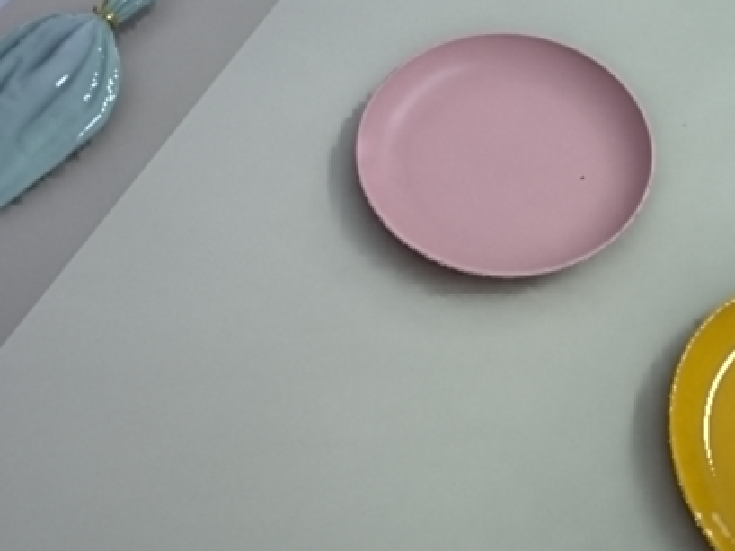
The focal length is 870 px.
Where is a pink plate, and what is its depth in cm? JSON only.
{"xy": [446, 140], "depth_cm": 58.2}
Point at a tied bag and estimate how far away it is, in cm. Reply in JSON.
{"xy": [6, 139], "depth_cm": 56.0}
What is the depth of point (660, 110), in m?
0.606
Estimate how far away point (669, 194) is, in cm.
56.8
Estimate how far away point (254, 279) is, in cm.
53.0
